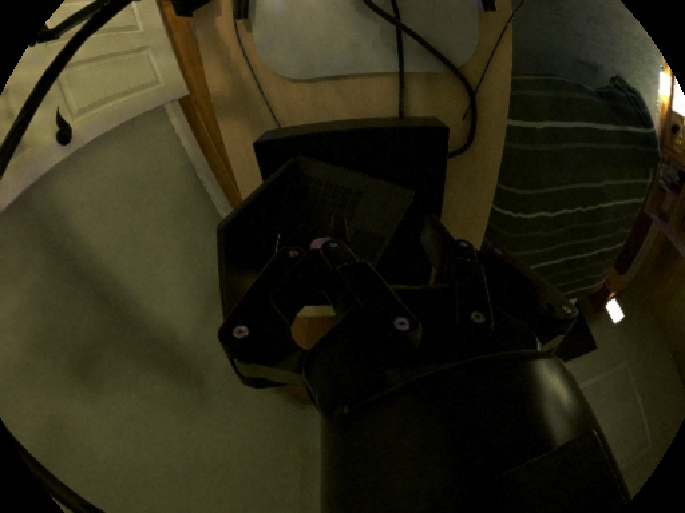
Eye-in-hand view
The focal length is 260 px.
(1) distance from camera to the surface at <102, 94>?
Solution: 55.5 centimetres.
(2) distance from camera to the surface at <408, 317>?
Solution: 7.4 centimetres.
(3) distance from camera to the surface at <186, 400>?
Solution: 97.1 centimetres.
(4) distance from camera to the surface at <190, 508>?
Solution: 66.9 centimetres.
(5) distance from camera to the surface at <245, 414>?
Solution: 137.2 centimetres.
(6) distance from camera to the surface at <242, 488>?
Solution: 106.5 centimetres.
